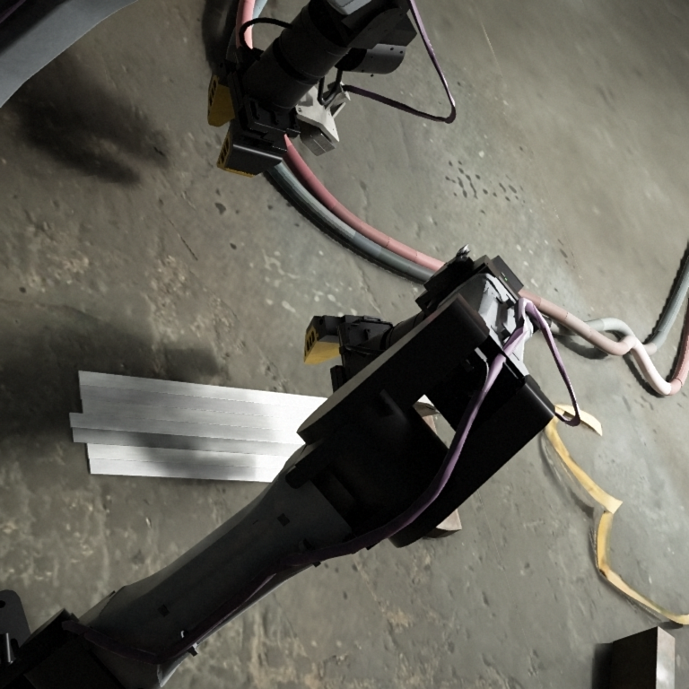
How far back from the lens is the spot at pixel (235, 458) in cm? ~100.3 centimeters
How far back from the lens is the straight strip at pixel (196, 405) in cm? ~100.4 centimeters
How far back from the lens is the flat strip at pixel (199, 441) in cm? ~98.6 centimeters
